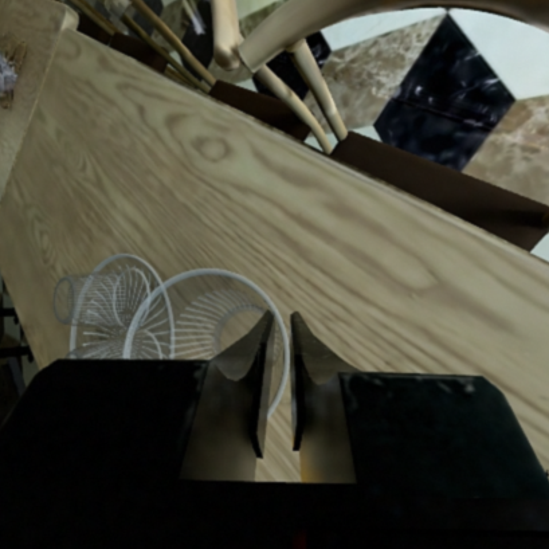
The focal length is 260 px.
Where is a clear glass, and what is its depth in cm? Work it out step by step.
Location: (120, 301)
Edges: (102, 271), (102, 327)
Span in the image = 327 - 271 = 56 px
True span: about 7.0 cm
Depth = focal length * true span / span in the image = 260 * 7.0 / 56 = 32.5 cm
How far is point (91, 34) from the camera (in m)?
1.156
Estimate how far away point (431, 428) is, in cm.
2.8
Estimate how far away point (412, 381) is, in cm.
3.1
